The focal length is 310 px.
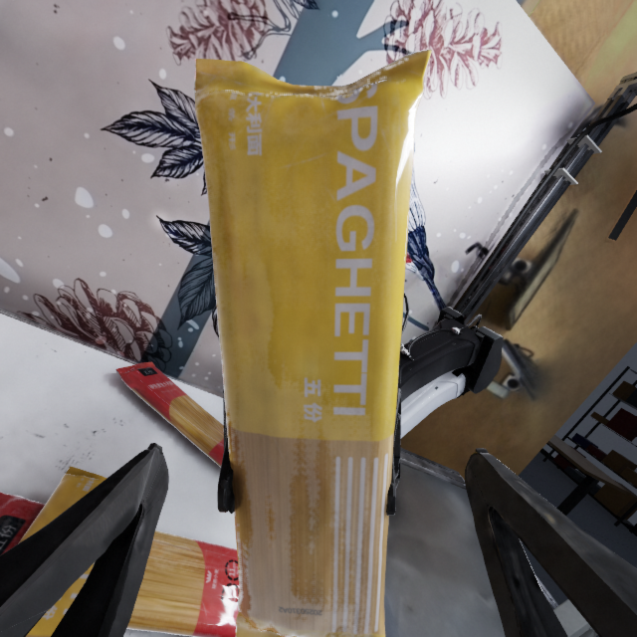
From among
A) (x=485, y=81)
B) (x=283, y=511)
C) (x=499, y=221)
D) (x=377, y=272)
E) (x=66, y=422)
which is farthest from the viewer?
(x=499, y=221)

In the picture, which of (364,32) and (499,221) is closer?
(364,32)

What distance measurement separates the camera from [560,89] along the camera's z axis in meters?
0.653

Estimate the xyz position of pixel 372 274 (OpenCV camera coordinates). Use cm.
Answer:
(2.0, -1.7, 11.7)

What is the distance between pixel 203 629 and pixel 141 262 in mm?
561

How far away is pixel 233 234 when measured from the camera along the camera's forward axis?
0.119 m

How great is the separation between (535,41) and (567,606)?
3.655 ft

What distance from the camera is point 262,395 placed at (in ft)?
0.442

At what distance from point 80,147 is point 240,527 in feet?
2.126

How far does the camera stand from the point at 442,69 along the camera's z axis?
0.593 meters

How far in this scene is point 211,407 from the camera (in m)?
0.616

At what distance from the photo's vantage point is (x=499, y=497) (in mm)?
81

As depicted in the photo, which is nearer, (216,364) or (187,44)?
(187,44)

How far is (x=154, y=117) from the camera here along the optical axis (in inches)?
20.78

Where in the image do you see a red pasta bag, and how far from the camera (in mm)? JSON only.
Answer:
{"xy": [201, 423], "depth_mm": 516}

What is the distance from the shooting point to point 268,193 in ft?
0.369

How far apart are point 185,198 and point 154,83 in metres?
0.178

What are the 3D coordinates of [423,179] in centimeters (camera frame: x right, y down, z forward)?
(22.0, -29.1, 65.5)
